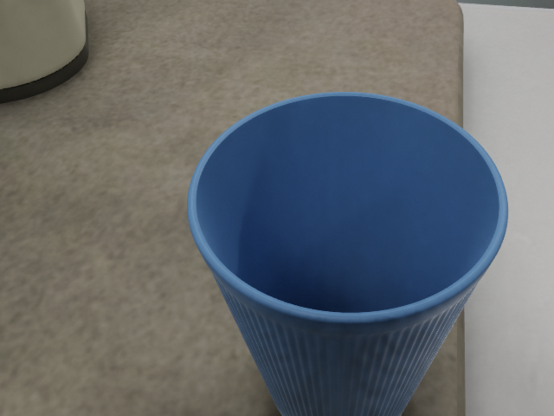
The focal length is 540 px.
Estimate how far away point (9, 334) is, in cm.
23.4
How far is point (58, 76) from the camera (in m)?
0.36
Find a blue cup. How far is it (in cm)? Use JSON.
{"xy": [384, 211], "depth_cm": 18.9}
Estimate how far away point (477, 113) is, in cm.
41.5
